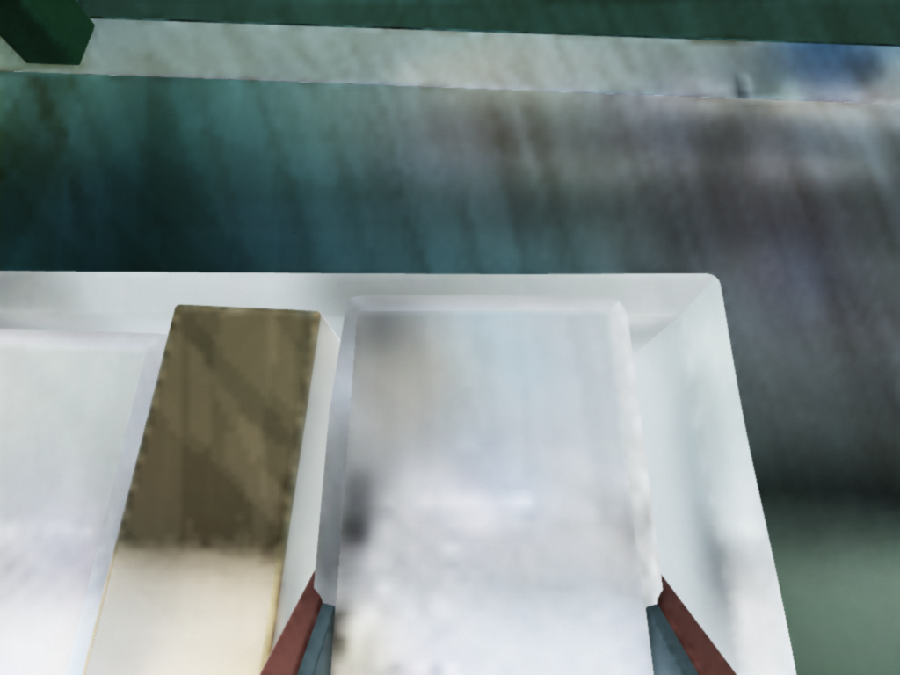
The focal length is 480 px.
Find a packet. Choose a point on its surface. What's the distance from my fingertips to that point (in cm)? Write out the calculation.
Where the fingertips would meet: pixel (482, 576), depth ≈ 12.7 cm
Packet: pixel (468, 465), depth ≈ 11.3 cm
Forward = object depth - fingertip depth = 11.3 - 12.7 = -1.4 cm
Right of the fingertips ≈ -0.4 cm
Down from the fingertips ≈ -3.3 cm
Distance = sqrt(forward^2 + right^2 + down^2) = sqrt((-1.4)^2 + (-0.4)^2 + (-3.3)^2) = 3.6 cm
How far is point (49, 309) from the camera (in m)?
0.149
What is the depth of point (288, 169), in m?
0.296
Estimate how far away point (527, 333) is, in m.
0.124
